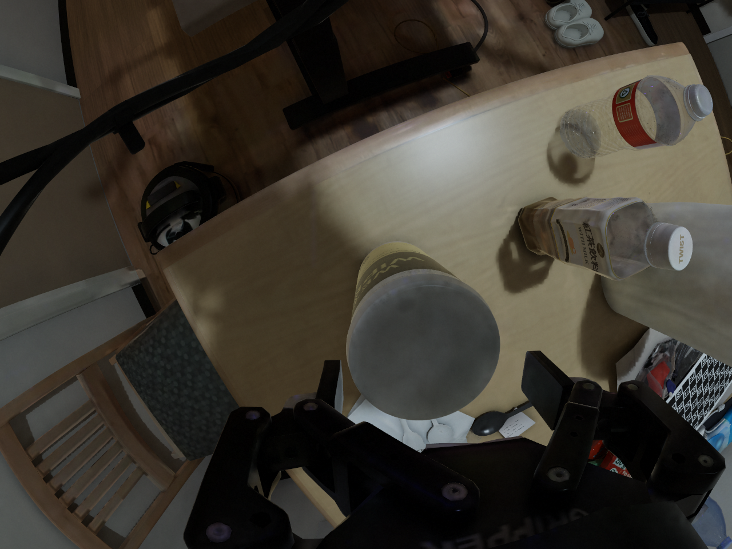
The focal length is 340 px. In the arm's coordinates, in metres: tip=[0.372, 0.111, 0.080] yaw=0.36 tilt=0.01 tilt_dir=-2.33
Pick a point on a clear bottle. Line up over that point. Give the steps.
Clear bottle: pixel (603, 239)
Going straight down, the gripper lands at: (428, 354)
Gap right in the picture ≈ 0.144 m
Gap up in the picture ≈ 0.056 m
Picture right, in the arm's axes = (cos(yaw), sin(yaw)) = (cos(0.36), sin(0.36)) = (0.936, 0.352)
Picture up, in the arm's axes = (-sin(yaw), cos(yaw)) = (-0.352, 0.936)
Move = gap right × picture right + gap up × picture up = 0.144 × (0.936, 0.352) + 0.056 × (-0.352, 0.936) = (0.115, 0.103) m
New position = tip + move = (0.372, 0.111) + (0.115, 0.103) = (0.487, 0.214) m
Length of the move = √(0.115² + 0.103²) = 0.154 m
Lined up before the move (within 0.02 m)? 0.154 ≥ 0.02, so no
